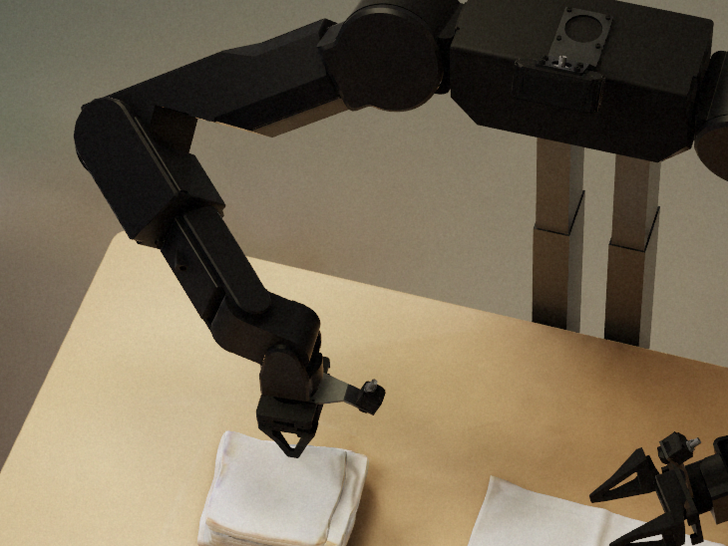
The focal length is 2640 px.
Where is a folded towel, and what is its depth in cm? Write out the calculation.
Location: (286, 505)
Edge pixels: (216, 481), (338, 502)
Apparent span = √((338 - 216)² + (502 - 481)²) = 124 px
Actual span ≈ 14.4 cm
Depth = focal length · actual span / apparent span = 2640 · 14.4 / 124 = 306.6 cm
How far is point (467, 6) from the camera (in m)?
2.80
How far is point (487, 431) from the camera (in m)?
3.21
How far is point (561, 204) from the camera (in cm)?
313.2
